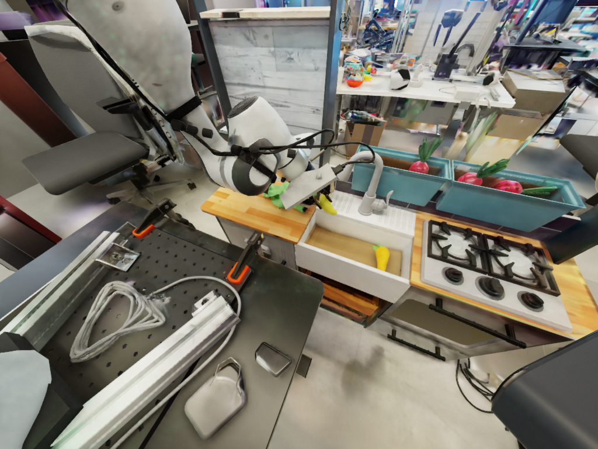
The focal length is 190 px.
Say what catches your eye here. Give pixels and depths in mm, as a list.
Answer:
- grey cable (129, 431): 236 mm
- oven drawer (433, 346): 761 mm
- small case (214, 416): 248 mm
- office chair (120, 124): 1158 mm

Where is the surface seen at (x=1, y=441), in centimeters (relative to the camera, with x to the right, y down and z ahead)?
(-28.5, 20.7, 18.5)

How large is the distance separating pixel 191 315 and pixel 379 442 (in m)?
0.89

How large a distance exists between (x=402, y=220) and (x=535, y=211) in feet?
0.96

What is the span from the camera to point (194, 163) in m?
1.83

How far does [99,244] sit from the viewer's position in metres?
0.38

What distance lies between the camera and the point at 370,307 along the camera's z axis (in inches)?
28.64

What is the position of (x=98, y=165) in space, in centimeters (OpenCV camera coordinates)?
(-102.7, -30.0, 99.0)

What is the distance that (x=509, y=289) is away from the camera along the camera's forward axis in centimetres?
46.9

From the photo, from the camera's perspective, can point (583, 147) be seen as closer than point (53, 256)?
No

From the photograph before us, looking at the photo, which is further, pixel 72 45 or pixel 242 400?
pixel 72 45

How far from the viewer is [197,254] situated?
40.2 centimetres

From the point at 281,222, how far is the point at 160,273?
1.175 feet

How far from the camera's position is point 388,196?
579 millimetres

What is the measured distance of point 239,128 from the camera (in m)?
0.34

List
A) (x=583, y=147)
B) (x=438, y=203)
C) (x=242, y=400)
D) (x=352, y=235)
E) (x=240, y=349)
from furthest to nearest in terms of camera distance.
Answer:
(x=583, y=147), (x=352, y=235), (x=438, y=203), (x=240, y=349), (x=242, y=400)

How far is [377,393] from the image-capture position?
794mm

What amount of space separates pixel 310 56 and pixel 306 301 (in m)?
0.54
